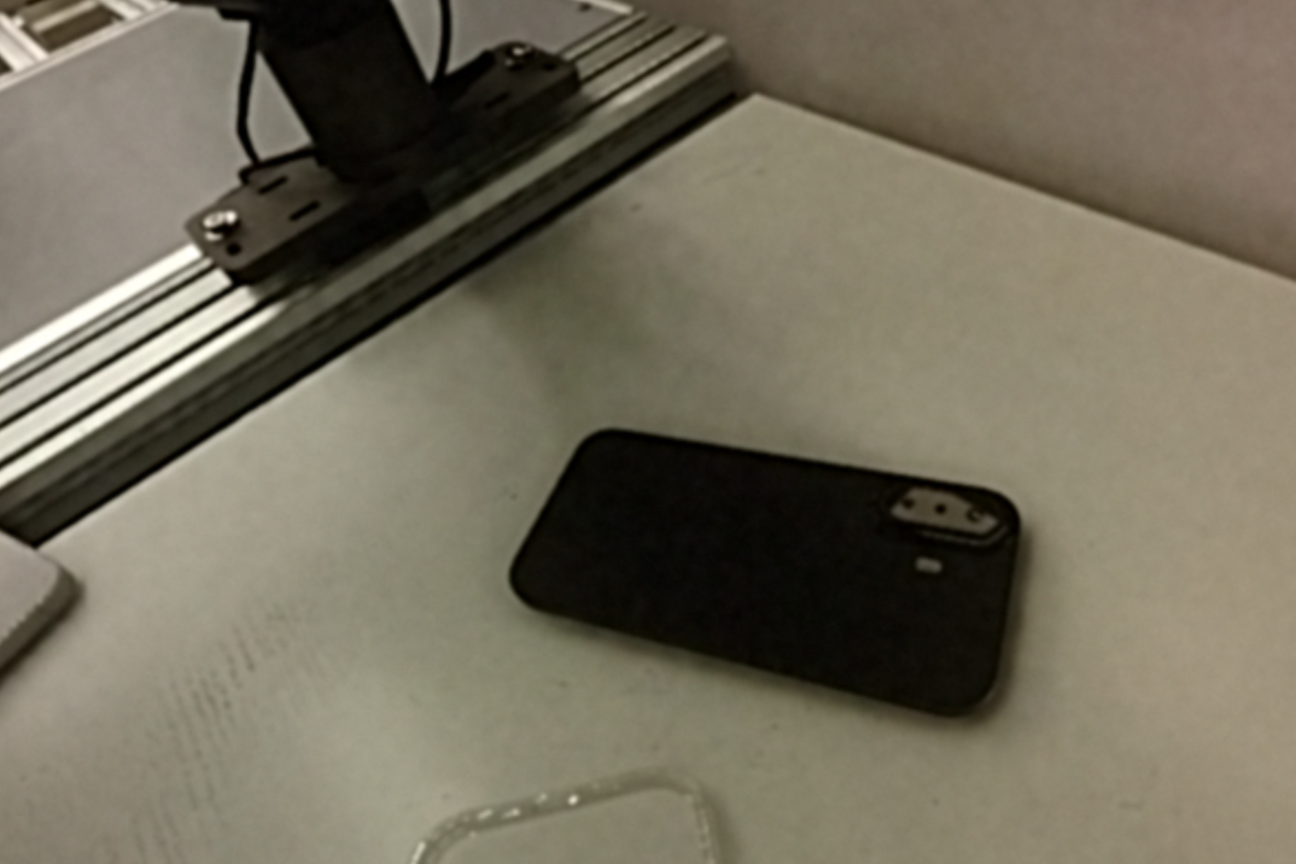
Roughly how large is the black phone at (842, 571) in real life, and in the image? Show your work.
True span ≈ 14.6 cm
Edges: (546, 498), (1007, 613)
Span in the image = √((1007 − 546)² + (613 − 498)²) = 475 px
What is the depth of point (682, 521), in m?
0.25
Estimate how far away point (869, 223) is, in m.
0.34
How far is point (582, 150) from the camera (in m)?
0.43
